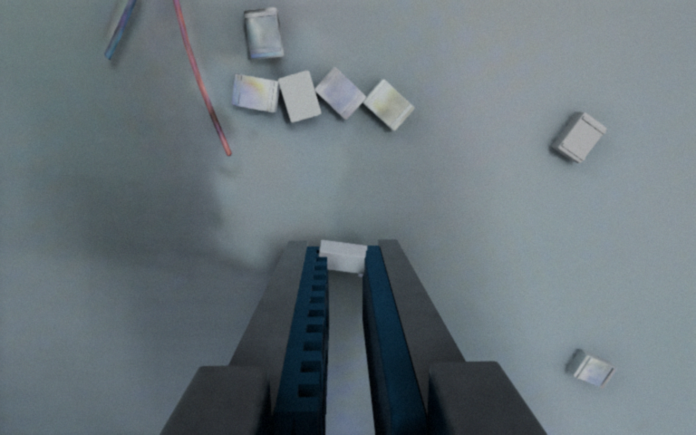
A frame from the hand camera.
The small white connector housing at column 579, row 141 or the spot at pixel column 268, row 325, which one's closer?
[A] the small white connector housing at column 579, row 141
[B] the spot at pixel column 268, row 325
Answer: [B]
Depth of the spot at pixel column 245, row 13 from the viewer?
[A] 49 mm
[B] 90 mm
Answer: [B]
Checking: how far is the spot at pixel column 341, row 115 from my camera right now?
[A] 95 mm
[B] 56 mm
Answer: [A]
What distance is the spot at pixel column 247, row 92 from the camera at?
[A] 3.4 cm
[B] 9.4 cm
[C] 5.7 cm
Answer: [B]
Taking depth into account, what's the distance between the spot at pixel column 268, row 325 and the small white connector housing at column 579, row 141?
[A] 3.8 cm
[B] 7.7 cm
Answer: [B]
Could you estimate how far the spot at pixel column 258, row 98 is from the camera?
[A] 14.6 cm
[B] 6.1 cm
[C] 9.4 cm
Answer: [C]
